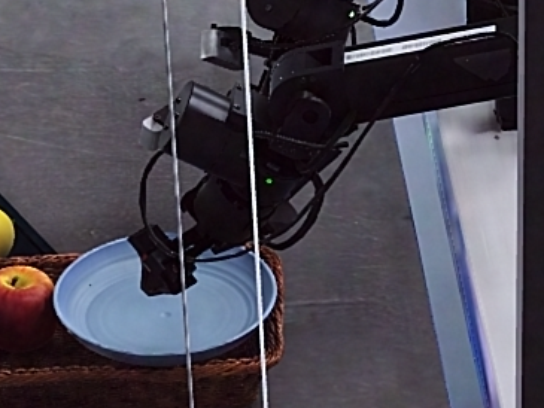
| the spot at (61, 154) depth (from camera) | 3.92 metres. |
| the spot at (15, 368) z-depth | 3.59 metres. |
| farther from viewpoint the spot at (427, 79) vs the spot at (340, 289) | The spot at (340, 289). |
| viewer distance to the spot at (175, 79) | 4.04 metres. |
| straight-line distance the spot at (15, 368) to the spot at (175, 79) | 0.54 metres. |
